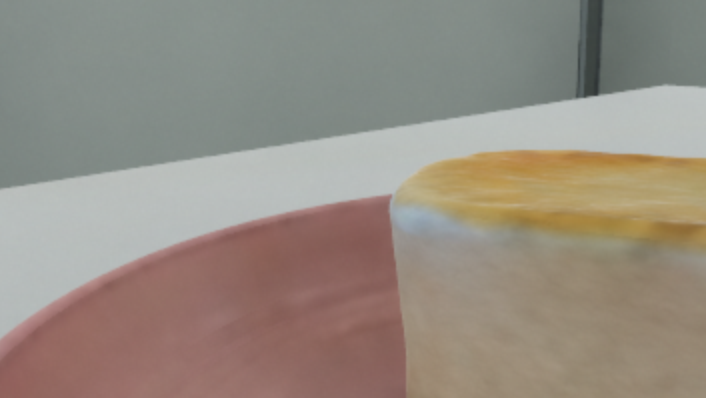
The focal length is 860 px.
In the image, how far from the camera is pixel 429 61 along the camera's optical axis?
1.179 meters

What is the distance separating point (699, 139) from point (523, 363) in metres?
0.356

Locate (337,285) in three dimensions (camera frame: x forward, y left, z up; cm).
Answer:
(18.5, 0.3, -1.9)

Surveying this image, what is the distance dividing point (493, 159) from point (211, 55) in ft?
2.810

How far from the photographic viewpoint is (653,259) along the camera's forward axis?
105mm

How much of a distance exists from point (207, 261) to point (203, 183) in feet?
0.666

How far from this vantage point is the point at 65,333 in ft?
0.432

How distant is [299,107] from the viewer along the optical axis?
1061 mm

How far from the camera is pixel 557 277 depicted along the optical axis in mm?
113

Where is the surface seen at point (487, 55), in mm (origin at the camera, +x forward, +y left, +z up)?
(1245, -194, 208)

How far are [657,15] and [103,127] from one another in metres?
0.855

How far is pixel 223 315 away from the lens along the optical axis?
16.4 cm

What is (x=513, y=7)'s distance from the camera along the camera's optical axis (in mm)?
1262

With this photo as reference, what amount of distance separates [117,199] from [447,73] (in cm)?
90.7

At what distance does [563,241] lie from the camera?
111 millimetres

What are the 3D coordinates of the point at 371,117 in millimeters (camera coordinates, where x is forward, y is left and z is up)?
(1132, -24, 108)

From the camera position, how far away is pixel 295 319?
174 millimetres
